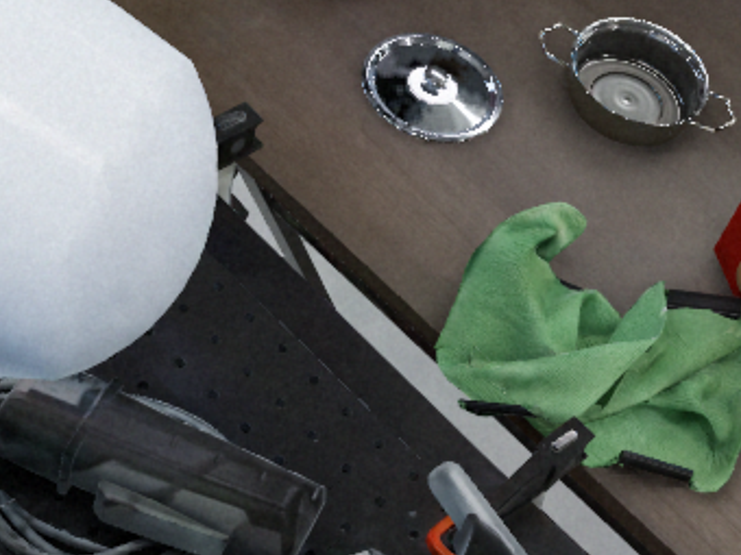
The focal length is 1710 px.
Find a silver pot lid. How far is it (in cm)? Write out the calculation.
Pixel: (428, 72)
Edges: (362, 64), (500, 110)
Span in the image = sqrt((500 - 362)**2 + (110 - 64)**2) = 145 px
Real span ~ 9.8 cm
Depth = focal length * real span / span in the image = 1710 * 9.8 / 145 = 115.6 cm
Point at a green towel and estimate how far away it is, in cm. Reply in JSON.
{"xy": [628, 392], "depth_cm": 104.3}
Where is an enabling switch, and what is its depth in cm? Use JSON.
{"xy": [96, 438], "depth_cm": 80.0}
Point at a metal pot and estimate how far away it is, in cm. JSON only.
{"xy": [637, 85], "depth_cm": 120.3}
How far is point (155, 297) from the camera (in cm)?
44.4
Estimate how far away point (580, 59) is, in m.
1.198
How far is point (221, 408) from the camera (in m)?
0.889
